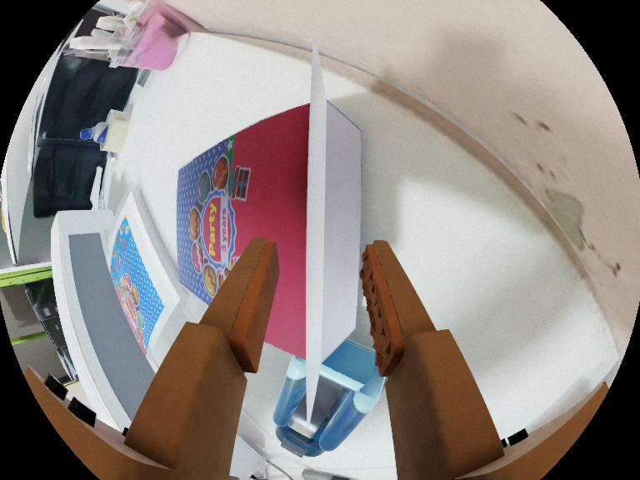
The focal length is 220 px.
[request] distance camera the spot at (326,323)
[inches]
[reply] Maybe 4.0 inches.
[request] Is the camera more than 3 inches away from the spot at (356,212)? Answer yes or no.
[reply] Yes
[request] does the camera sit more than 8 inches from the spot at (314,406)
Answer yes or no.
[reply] No
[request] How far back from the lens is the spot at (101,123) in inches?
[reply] 10.3 inches, roughly.
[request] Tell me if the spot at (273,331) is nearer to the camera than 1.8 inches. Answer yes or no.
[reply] No
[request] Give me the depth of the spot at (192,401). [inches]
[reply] About 0.8 inches.
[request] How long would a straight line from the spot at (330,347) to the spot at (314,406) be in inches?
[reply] Around 1.5 inches, point to point.
